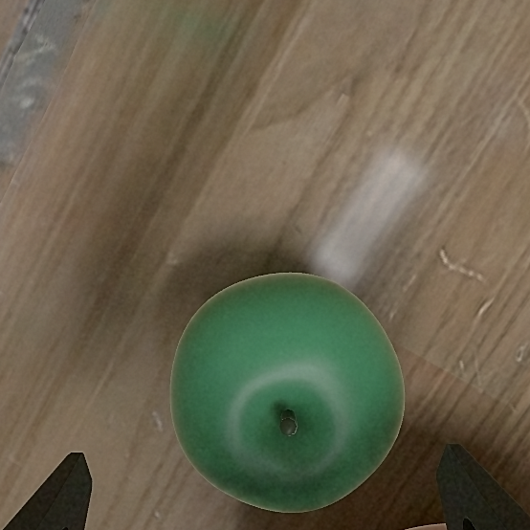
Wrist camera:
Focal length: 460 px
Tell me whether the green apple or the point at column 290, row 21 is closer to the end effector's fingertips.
Out of the green apple and the point at column 290, row 21, the TCP is closer to the green apple.
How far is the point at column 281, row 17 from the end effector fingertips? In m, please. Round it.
The separation between the fingertips and the point at column 281, row 17 measures 0.14 m.
